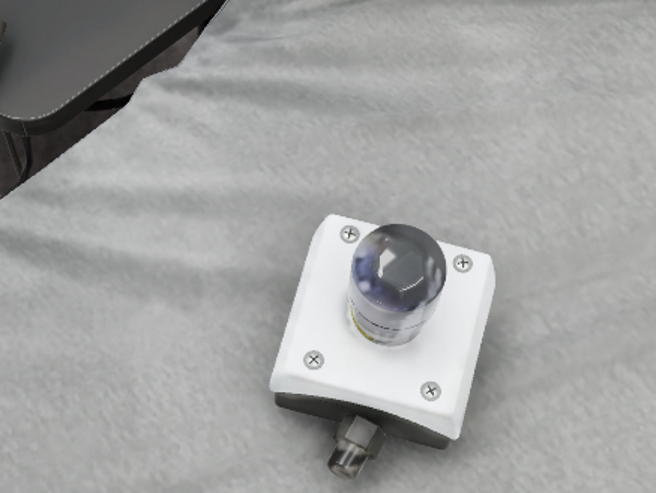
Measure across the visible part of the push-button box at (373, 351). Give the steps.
Real size ≈ 7.8 cm
Edges: (285, 329), (472, 376)
Size in pixels = sqrt((472 - 285)^2 + (376 - 329)^2) = 193 px
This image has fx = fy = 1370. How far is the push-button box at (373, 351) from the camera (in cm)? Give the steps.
Depth = focal length * real size / size in pixels = 1370 * 7.8 / 193 = 55.4 cm
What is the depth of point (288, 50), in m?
0.656
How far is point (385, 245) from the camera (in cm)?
50.9
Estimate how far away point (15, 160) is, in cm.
123.4
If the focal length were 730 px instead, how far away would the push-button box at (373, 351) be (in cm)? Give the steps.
Depth = focal length * real size / size in pixels = 730 * 7.8 / 193 = 29.5 cm
